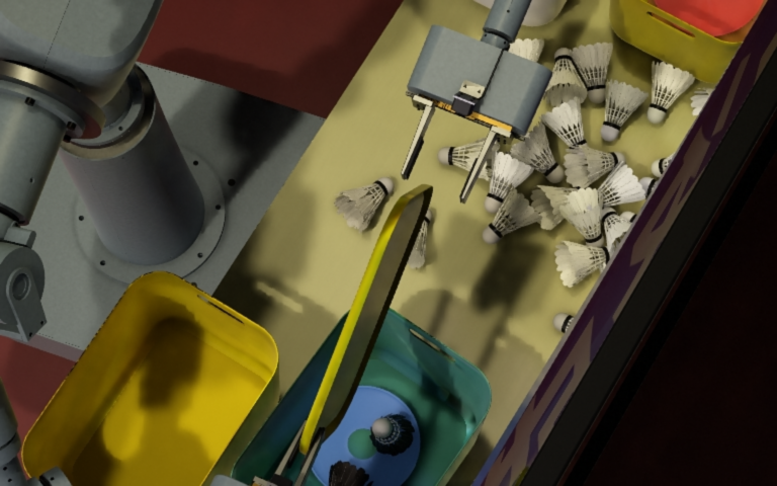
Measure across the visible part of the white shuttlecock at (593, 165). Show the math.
Real span ≈ 4.9 cm
Opposite edges: (590, 184), (596, 149)
Apparent span = sqrt((596 - 590)^2 + (184 - 149)^2) = 36 px
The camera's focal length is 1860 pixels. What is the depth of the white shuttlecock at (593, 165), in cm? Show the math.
Distance from the camera = focal length * real span / apparent span = 1860 * 4.9 / 36 = 253.2 cm
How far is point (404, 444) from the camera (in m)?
2.545
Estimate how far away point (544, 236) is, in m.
2.653
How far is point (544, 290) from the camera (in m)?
2.631
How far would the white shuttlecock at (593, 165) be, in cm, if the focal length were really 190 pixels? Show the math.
Distance from the camera = focal length * real span / apparent span = 190 * 4.9 / 36 = 25.9 cm
